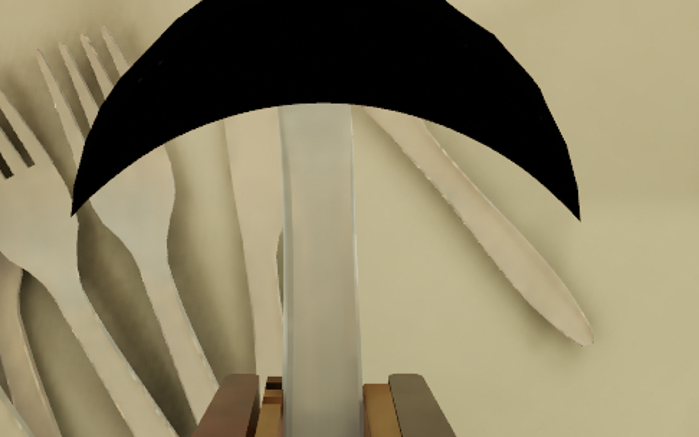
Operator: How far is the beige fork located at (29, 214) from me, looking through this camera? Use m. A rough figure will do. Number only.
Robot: 0.19
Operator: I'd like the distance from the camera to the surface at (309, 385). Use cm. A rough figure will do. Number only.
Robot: 8
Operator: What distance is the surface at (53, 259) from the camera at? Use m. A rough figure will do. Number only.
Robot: 0.19
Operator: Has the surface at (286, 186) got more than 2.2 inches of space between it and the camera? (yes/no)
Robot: Yes.
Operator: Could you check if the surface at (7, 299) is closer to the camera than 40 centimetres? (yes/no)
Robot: Yes.
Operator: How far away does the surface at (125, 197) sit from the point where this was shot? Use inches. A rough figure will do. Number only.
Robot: 8
